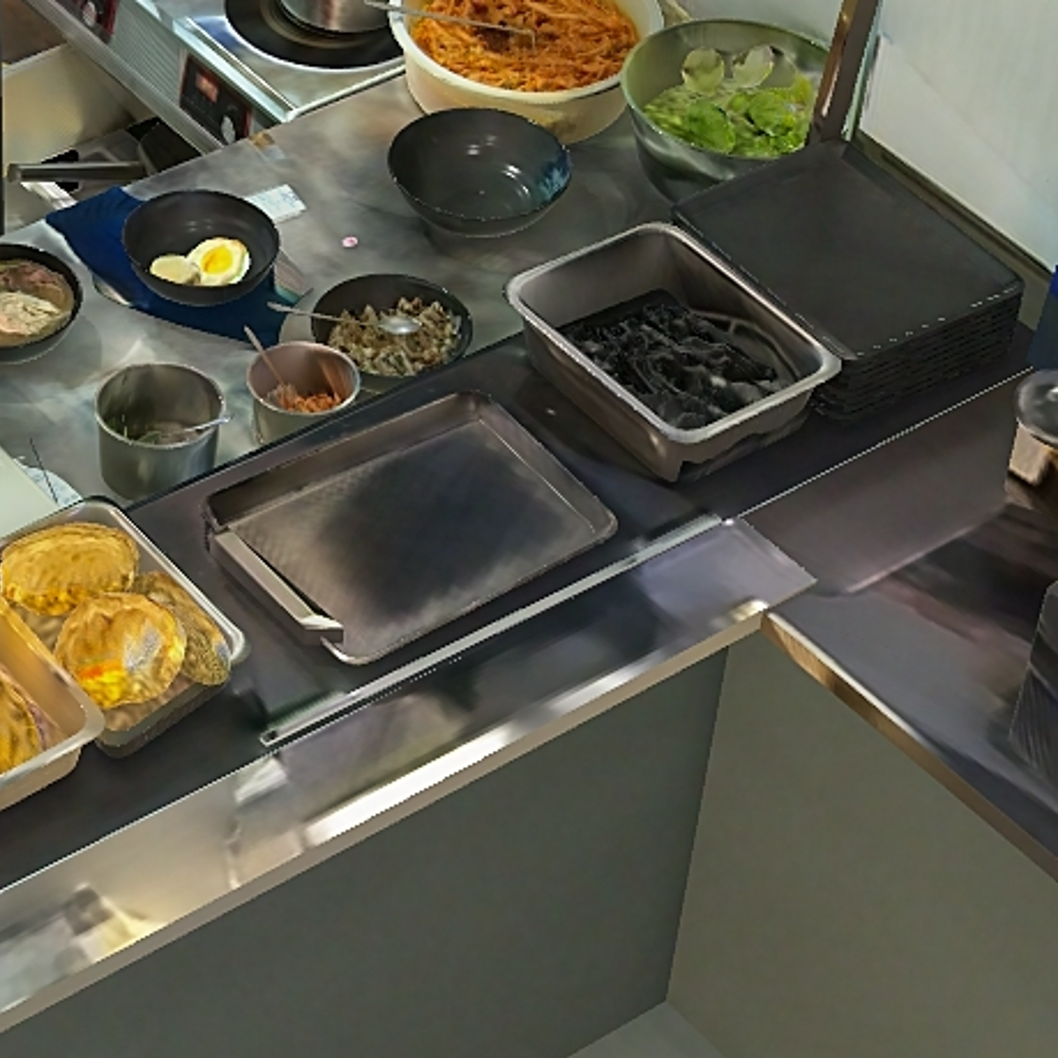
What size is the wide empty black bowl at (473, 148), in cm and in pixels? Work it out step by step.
Actual span ≈ 23.3 cm
Opposite edges: (389, 171), (571, 171)
Span in the image = 571 - 389 = 182 px
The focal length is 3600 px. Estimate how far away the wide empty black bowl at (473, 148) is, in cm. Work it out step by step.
Distance from the camera = focal length * actual span / span in the image = 3600 * 23.3 / 182 = 460.9 cm
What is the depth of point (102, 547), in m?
3.943
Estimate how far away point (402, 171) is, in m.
4.648
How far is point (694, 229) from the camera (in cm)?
433.2
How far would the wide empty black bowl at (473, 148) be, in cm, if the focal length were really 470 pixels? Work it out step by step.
Distance from the camera = focal length * actual span / span in the image = 470 * 23.3 / 182 = 60.2 cm
